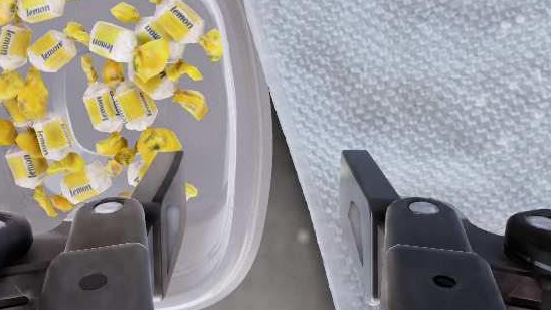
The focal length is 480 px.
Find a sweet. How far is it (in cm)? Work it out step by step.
Location: (183, 22)
Opposite edges: (164, 29), (188, 6)
Span in the image = sqrt((188 - 164)^2 + (29 - 6)^2) = 33 px
Physical span: about 1.6 cm
Distance from the camera = focal length * physical span / span in the image = 480 * 1.6 / 33 = 23.3 cm
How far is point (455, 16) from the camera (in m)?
0.204
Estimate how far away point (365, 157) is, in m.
0.120
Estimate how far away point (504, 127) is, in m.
0.208
